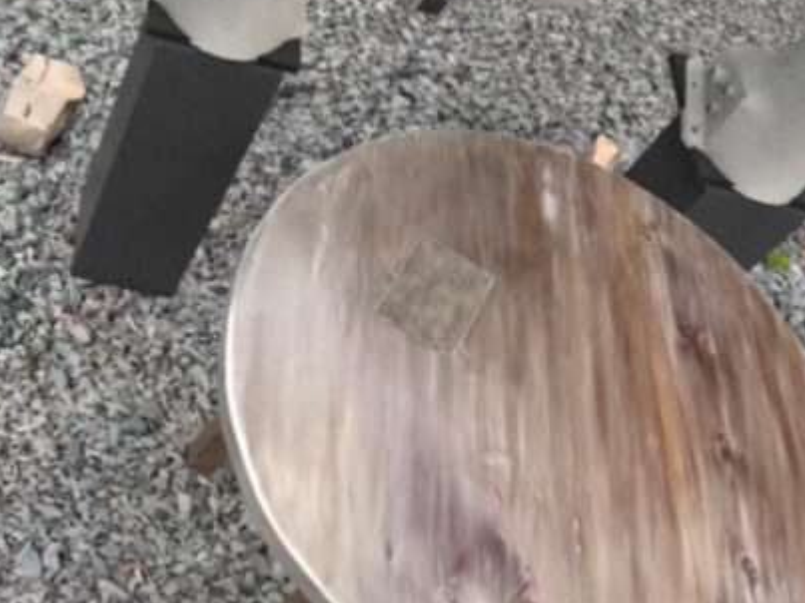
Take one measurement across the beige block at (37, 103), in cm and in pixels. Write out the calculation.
Real size ≈ 8.9 cm
Edge pixels: (9, 85), (63, 121)
Apparent size = sqrt((63 - 9)^2 + (121 - 85)^2) = 65 px
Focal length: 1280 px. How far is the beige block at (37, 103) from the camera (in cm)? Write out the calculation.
Depth = focal length * real size / apparent size = 1280 * 8.9 / 65 = 175.3 cm
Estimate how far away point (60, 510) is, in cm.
150.1
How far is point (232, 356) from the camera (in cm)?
103.4
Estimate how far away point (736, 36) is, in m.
2.53
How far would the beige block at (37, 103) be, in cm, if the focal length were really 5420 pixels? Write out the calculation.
Depth = focal length * real size / apparent size = 5420 * 8.9 / 65 = 742.1 cm
